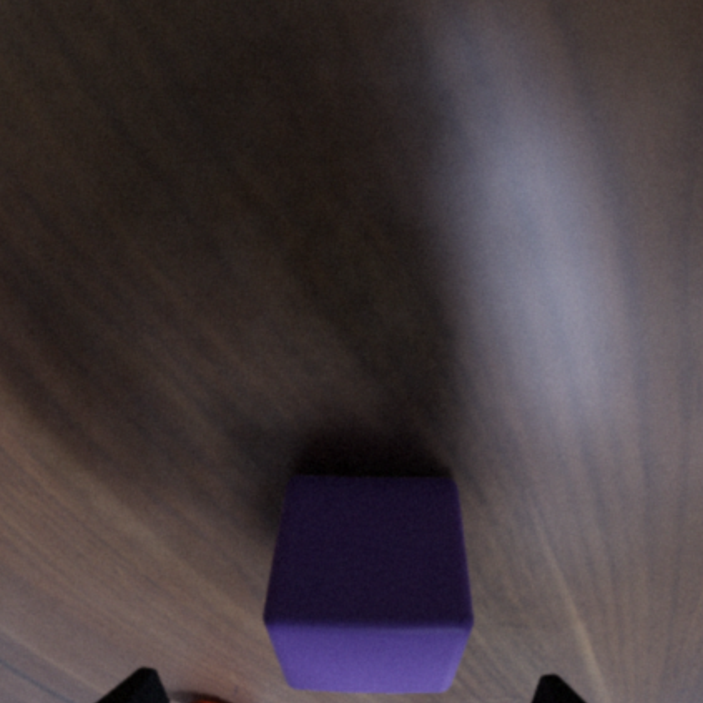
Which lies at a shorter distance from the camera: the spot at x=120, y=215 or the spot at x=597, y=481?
spot at x=120, y=215
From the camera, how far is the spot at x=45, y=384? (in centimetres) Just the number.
11.5
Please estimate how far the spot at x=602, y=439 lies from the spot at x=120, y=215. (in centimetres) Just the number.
11.7
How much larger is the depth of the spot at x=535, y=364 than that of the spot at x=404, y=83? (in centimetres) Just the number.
2.9
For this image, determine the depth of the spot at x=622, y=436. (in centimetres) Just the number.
11.5
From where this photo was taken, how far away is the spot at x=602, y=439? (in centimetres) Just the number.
11.6
